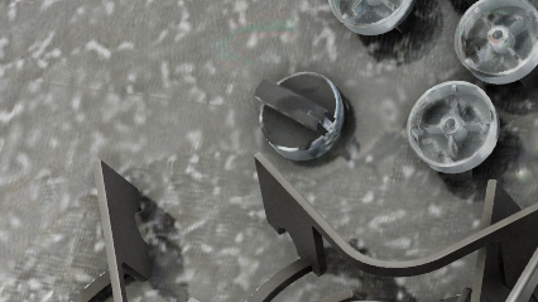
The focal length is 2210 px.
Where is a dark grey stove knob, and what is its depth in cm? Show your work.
Location: (294, 101)
Edges: (260, 124), (348, 107)
Size in the image = √((348 - 260)² + (124 - 107)²) = 90 px
Real size ≈ 4.3 cm
Distance = focal length · real size / size in the image = 2210 · 4.3 / 90 = 105.6 cm
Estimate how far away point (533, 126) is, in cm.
101.2
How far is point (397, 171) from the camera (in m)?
1.025
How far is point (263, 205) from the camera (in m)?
1.041
